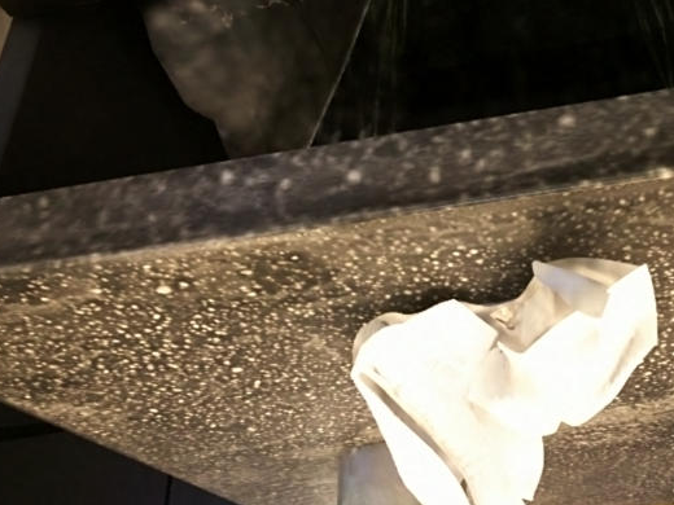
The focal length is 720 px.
The estimated depth of the crumpled paper at (447, 420) from the camera is 26.3 cm.
Out of point (664, 154) and point (578, 8), the one further from the camera is point (578, 8).
The distance from the camera to point (459, 298) is 27.6 cm.
